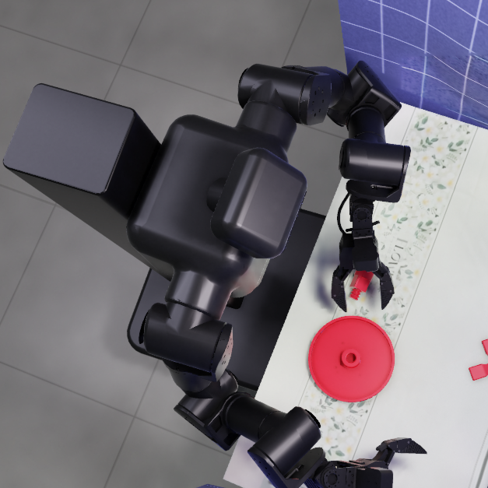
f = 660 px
Edge to edge, how wide is the red round base plate? Use a full sentence. Answer: From the image, the width of the red round base plate is estimated at 0.20 m.
